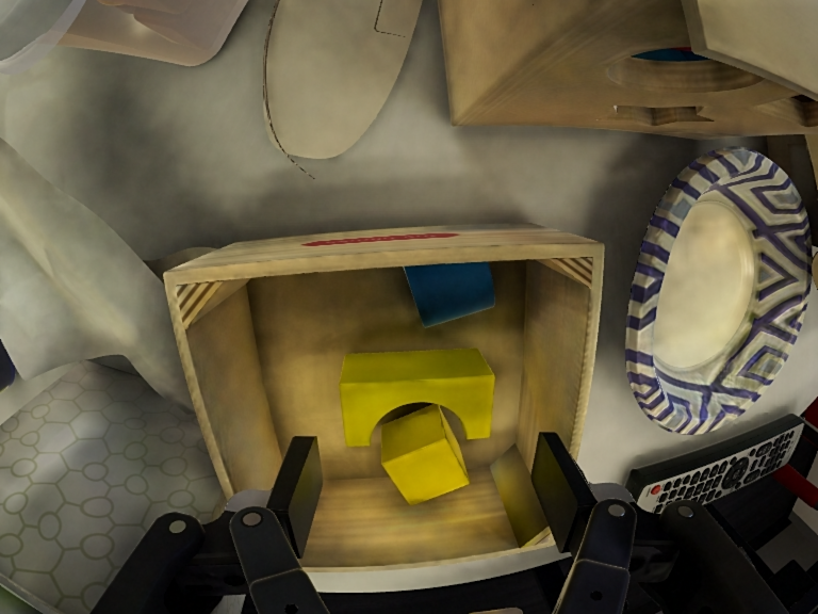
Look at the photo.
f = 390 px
Is the oval card @ (343, 69) at a distance of less than 100 mm from the tips of the gripper fingers? Answer yes or no.
No.
Is the closest approach of the TCP's axis to the yellow cube @ (420, 459) within 40 mm? Answer yes or no.
Yes.
pointing at the patterned paper plate @ (752, 215): required horizontal and vertical move
Report lengths in mm. Count right and up as positive.
[188, 91]
How far must I push the gripper forward so the fingertips line up with the yellow cube @ (420, 459)? Report lengths in mm.
20
